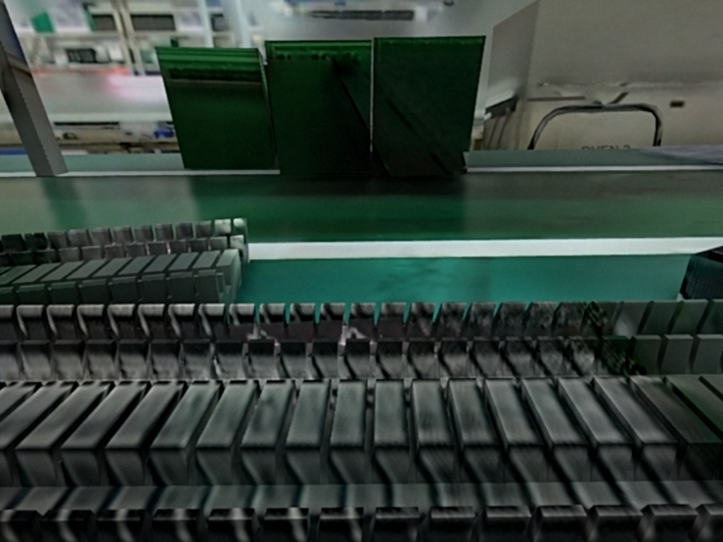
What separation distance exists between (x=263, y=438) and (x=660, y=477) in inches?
5.30

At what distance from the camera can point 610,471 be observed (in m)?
0.117

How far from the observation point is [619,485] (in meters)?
0.116

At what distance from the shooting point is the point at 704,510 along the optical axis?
9.1 cm

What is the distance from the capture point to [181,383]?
15.7cm

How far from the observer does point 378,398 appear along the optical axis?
5.60 inches

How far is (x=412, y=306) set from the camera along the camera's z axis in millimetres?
185

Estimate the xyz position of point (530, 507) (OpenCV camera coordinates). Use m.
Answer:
(0.055, 0.077, 0.112)

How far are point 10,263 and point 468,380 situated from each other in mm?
341

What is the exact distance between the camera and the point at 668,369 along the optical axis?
16.4 centimetres

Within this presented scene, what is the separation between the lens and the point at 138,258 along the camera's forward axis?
11.50 inches

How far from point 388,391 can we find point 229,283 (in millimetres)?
169

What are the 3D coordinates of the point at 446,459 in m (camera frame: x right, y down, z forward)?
(0.029, 0.064, 0.121)

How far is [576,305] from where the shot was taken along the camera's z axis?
0.179m

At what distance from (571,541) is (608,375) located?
96 millimetres

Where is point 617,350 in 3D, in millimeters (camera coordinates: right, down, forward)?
(119, 39, 165)
